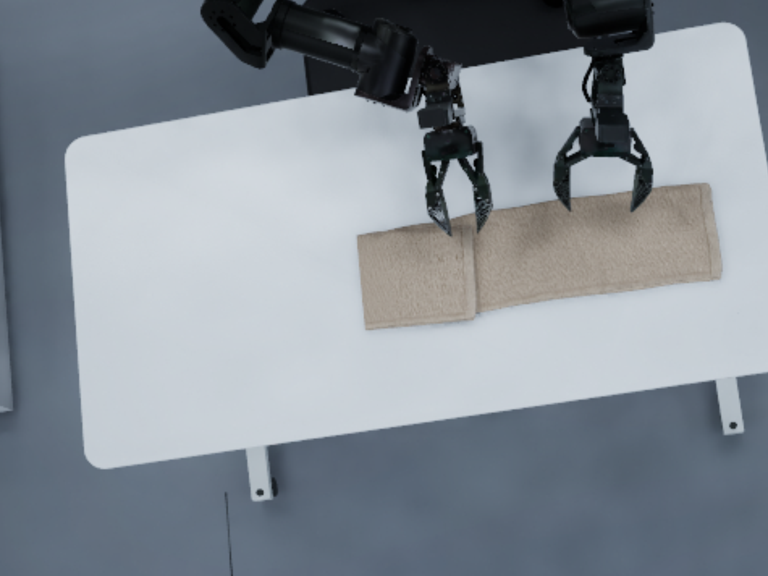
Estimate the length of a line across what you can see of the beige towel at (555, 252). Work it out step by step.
Physical size ≈ 59.1 cm
Edges: (360, 284), (716, 226)
Size in pixels = sqrt((716 - 360)^2 + (284 - 226)^2) = 361 px
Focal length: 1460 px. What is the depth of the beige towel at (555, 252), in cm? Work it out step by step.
Distance from the camera = focal length * physical size / size in pixels = 1460 * 59.1 / 361 = 239.0 cm
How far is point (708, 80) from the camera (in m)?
2.41
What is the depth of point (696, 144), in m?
2.39
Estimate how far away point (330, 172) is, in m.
2.48
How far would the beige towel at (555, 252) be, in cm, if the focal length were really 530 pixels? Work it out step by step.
Distance from the camera = focal length * physical size / size in pixels = 530 * 59.1 / 361 = 86.8 cm
